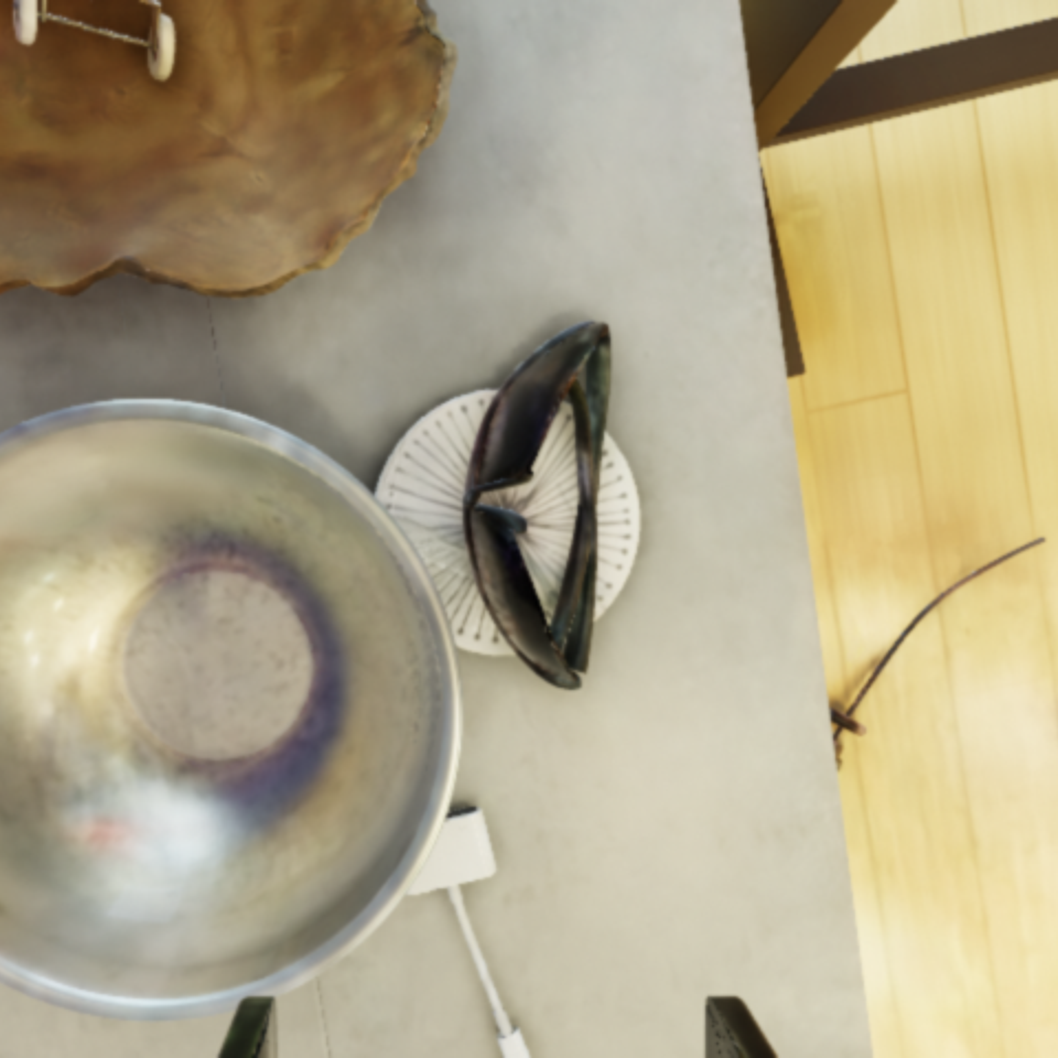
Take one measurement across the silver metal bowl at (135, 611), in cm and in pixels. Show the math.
Actual size ≈ 19.6 cm
Edge pixels: (147, 399), (147, 1020)
Size in the image = 1020 - 399 = 621 px
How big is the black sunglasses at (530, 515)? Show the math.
Actual size ≈ 11.8 cm
Edge pixels: (521, 658), (543, 344)
Size in the image = √((543 - 521)² + (658 - 344)²) = 315 px
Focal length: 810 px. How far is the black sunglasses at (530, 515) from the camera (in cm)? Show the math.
Distance = focal length × actual size / size in the image = 810 × 11.8 / 315 = 30.3 cm
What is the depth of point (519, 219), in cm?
31.7
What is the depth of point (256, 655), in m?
0.325
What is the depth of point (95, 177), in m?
0.296
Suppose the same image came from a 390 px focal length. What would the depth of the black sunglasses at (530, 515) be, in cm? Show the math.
Distance = focal length × actual size / size in the image = 390 × 11.8 / 315 = 14.6 cm
